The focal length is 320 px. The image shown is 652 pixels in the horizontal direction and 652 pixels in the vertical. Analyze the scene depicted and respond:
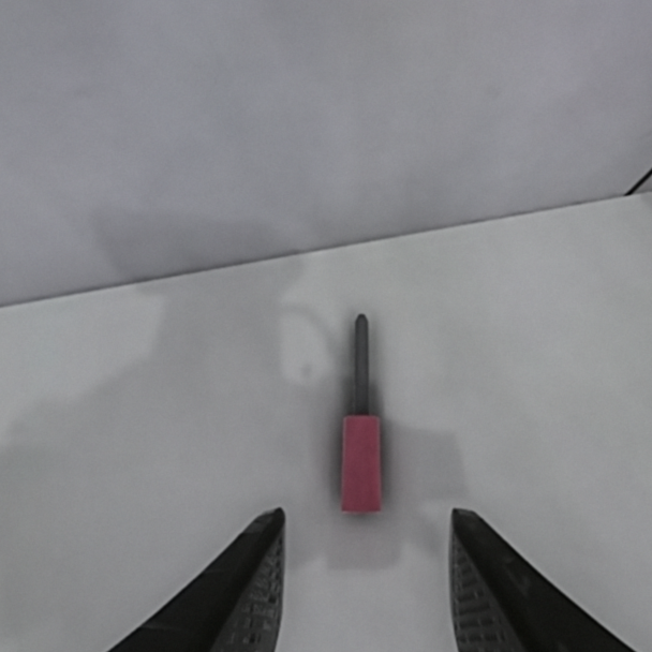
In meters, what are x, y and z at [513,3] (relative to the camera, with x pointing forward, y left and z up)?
(0.067, -0.052, 0.089)

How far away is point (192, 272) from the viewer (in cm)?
17.4

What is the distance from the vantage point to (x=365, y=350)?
5.36 inches

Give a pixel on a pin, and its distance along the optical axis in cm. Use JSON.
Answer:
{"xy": [354, 452], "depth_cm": 11.9}

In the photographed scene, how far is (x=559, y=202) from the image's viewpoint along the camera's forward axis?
0.153m

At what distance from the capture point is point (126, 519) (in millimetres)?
137

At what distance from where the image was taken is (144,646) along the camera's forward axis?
0.050 meters

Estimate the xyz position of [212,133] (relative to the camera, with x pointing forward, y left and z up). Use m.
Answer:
(0.099, 0.034, 0.064)

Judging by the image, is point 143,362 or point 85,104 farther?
point 143,362

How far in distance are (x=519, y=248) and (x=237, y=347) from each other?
0.475 feet

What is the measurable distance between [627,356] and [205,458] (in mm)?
178

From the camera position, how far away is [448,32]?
7.4 cm

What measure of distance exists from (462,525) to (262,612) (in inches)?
1.60

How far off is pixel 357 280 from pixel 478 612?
0.119 metres

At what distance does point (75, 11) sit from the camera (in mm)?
68

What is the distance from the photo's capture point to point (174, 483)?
0.139 metres

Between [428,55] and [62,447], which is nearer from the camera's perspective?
[428,55]
